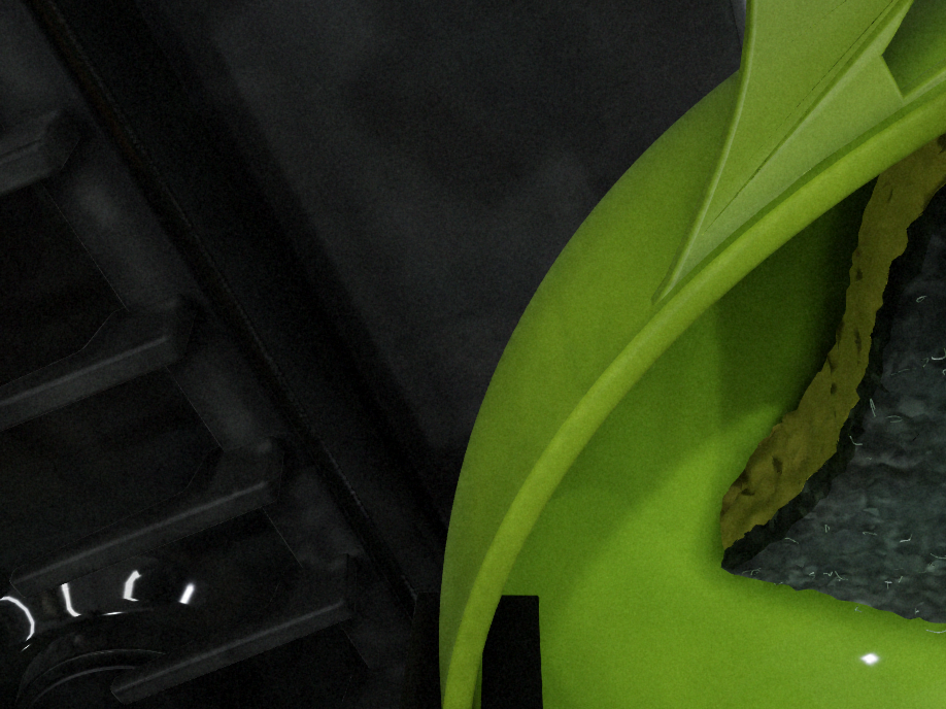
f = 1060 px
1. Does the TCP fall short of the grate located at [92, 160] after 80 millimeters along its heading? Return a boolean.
True
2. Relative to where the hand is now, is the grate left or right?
left
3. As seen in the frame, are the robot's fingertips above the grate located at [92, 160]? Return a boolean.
False
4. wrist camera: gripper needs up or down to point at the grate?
up
